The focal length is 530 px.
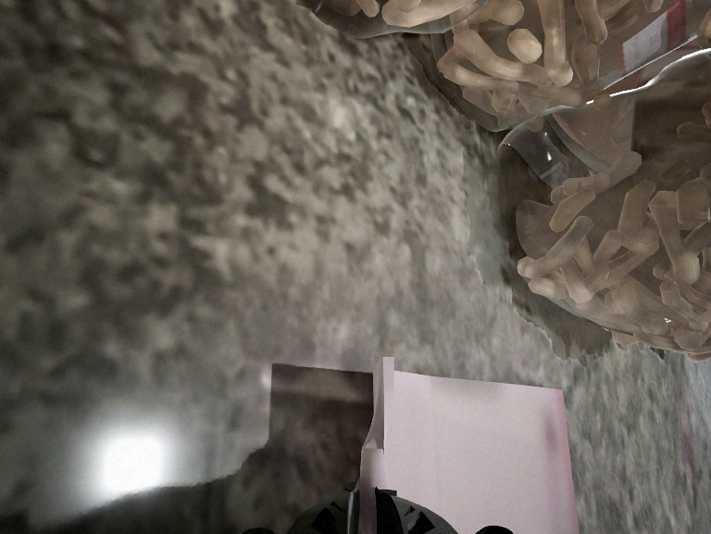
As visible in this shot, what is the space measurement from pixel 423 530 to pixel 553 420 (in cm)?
24.4

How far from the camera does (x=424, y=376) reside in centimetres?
28.0

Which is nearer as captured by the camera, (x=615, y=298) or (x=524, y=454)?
(x=524, y=454)

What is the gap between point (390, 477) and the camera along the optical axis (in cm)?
23.6

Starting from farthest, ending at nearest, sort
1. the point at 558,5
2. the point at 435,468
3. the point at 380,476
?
the point at 558,5
the point at 435,468
the point at 380,476

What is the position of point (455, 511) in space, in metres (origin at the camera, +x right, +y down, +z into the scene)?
(0.051, 0.126, 0.275)

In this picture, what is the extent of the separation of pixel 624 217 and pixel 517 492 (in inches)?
7.08

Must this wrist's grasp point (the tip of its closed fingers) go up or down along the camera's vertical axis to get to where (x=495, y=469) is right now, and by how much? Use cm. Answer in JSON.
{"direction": "down", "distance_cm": 3.5}

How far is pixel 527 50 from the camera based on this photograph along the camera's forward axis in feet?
1.103

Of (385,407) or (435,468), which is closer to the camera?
(385,407)

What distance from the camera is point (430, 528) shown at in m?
0.150

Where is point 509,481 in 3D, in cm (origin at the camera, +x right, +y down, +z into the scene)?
(9.1, 12.6, 31.3)

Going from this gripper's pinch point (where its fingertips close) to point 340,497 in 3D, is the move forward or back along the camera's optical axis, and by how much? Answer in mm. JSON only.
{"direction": "back", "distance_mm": 25}

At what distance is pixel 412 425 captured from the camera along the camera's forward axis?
26.1 cm

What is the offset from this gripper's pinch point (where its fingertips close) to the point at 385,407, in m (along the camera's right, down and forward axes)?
(0.005, -0.029, 0.012)

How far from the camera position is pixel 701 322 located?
34.3 cm

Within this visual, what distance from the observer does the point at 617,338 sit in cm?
41.4

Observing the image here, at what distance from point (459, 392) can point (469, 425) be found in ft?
0.064

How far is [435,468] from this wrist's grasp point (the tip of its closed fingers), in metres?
0.095

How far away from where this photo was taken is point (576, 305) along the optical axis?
0.373m

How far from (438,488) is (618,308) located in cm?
18.3

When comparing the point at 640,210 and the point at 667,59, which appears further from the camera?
the point at 667,59

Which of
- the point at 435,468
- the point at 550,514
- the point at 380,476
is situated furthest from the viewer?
the point at 550,514

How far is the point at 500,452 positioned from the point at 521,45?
0.251m

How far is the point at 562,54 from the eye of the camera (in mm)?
337

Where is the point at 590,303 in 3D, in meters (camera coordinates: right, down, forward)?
(0.162, 0.025, 0.367)

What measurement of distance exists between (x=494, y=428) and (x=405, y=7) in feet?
0.808
